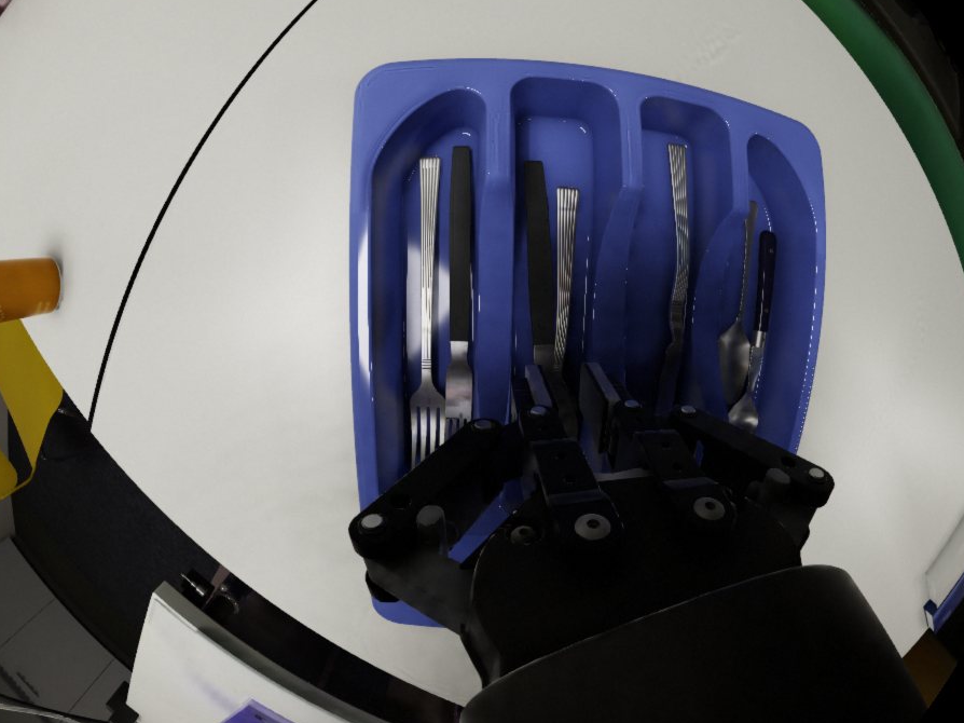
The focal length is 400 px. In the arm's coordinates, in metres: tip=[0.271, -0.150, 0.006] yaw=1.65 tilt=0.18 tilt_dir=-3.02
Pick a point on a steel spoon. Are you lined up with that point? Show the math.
Steel spoon: pixel (733, 343)
Where the gripper would land: (541, 357)
Error right in the image: about 0.136 m
Error up in the image: about 0.001 m
Image right, in the arm's axes = (cos(yaw), sin(yaw)) = (cos(1.65), sin(1.65)) = (-0.079, 0.997)
Image up, in the arm's axes = (-sin(yaw), cos(yaw)) = (-0.997, -0.079)
Move = error right * image right + error up * image up = 0.136 * (-0.079, 0.997) + 0.001 * (-0.997, -0.079) = (-0.012, 0.136) m
Target = tip + move = (0.271, -0.150) + (-0.012, 0.136) = (0.259, -0.014) m
Distance to move = sqrt((-0.012)^2 + 0.136^2) = 0.137 m
Lined up (within 0.02 m)? 0.137 >= 0.02, so no
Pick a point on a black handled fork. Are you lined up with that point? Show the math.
Black handled fork: pixel (463, 254)
Where the gripper would land: (541, 357)
Error right in the image: about -0.041 m
Error up in the image: about 0.060 m
Image right, in the arm's axes = (cos(yaw), sin(yaw)) = (cos(1.65), sin(1.65)) = (-0.079, 0.997)
Image up, in the arm's axes = (-sin(yaw), cos(yaw)) = (-0.997, -0.079)
Move = error right * image right + error up * image up = -0.041 * (-0.079, 0.997) + 0.060 * (-0.997, -0.079) = (-0.057, -0.046) m
Target = tip + move = (0.271, -0.150) + (-0.057, -0.046) = (0.214, -0.196) m
Distance to move = sqrt((-0.057)^2 + (-0.046)^2) = 0.073 m
Lined up (within 0.02 m)? 0.073 >= 0.02, so no
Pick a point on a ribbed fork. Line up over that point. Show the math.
Ribbed fork: pixel (429, 201)
Where the gripper would land: (541, 357)
Error right in the image: about -0.059 m
Error up in the image: about 0.093 m
Image right, in the arm's axes = (cos(yaw), sin(yaw)) = (cos(1.65), sin(1.65)) = (-0.079, 0.997)
Image up, in the arm's axes = (-sin(yaw), cos(yaw)) = (-0.997, -0.079)
Move = error right * image right + error up * image up = -0.059 * (-0.079, 0.997) + 0.093 * (-0.997, -0.079) = (-0.088, -0.066) m
Target = tip + move = (0.271, -0.150) + (-0.088, -0.066) = (0.183, -0.216) m
Distance to move = sqrt((-0.088)^2 + (-0.066)^2) = 0.110 m
Lined up to begin with (within 0.02 m)? 0.110 >= 0.02, so no
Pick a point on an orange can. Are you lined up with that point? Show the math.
Orange can: pixel (10, 290)
Where the gripper would land: (541, 357)
Error right in the image: about -0.428 m
Error up in the image: about 0.093 m
Image right, in the arm's axes = (cos(yaw), sin(yaw)) = (cos(1.65), sin(1.65)) = (-0.079, 0.997)
Image up, in the arm's axes = (-sin(yaw), cos(yaw)) = (-0.997, -0.079)
Move = error right * image right + error up * image up = -0.428 * (-0.079, 0.997) + 0.093 * (-0.997, -0.079) = (-0.059, -0.434) m
Target = tip + move = (0.271, -0.150) + (-0.059, -0.434) = (0.212, -0.584) m
Distance to move = sqrt((-0.059)^2 + (-0.434)^2) = 0.438 m
Lined up (within 0.02 m)? 0.438 >= 0.02, so no
